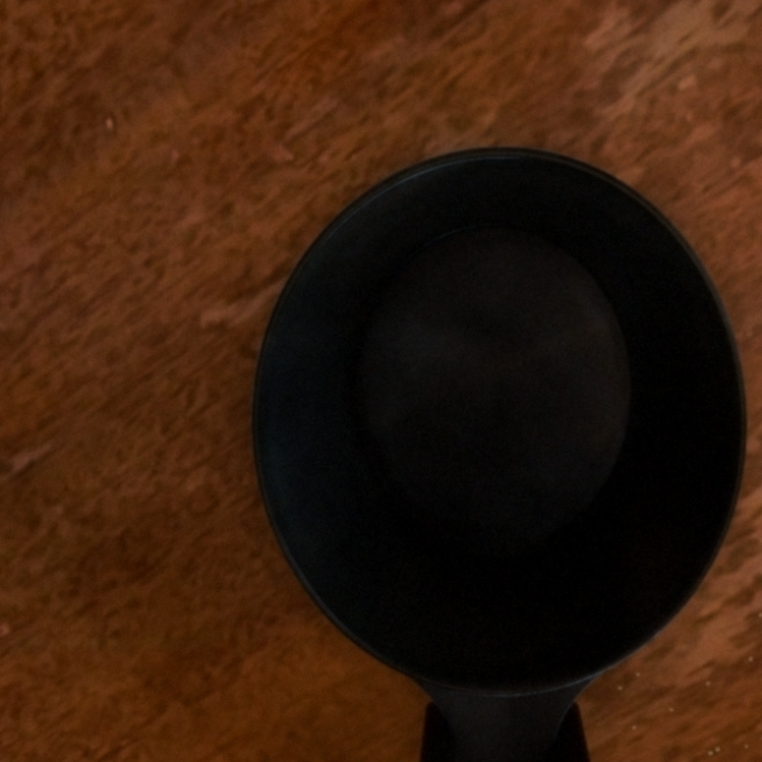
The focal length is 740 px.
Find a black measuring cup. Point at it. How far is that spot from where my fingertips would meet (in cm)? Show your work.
Where the fingertips would meet: at (500, 737), depth ≈ 15.8 cm
Black measuring cup: at (469, 414), depth ≈ 15.8 cm
Ahead = object depth - fingertip depth = 15.8 - 15.8 = 0.0 cm
Right of the fingertips ≈ -0.7 cm
Down from the fingertips ≈ -6.9 cm
Distance = √(ahead² + right² + down²) = √(0.0² + (-0.7)² + (-6.9)²) = 6.9 cm
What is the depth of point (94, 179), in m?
0.150
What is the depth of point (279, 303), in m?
0.114
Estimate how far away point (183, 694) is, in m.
0.184
